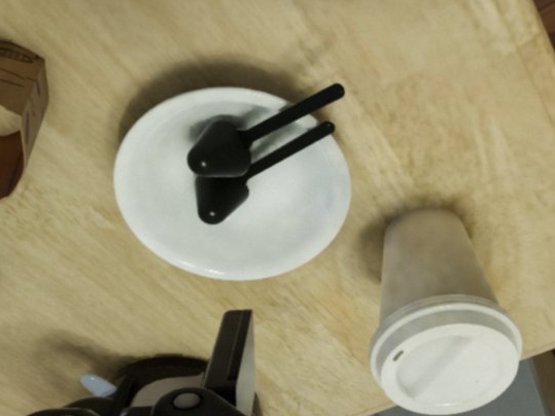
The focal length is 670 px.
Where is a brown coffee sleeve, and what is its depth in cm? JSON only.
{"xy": [3, 71], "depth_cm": 34.3}
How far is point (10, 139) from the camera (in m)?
0.401
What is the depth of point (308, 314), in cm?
52.6
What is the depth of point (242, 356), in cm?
13.0
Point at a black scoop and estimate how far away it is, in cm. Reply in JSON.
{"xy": [224, 149], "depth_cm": 37.6}
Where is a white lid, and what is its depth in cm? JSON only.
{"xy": [445, 355], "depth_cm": 38.2}
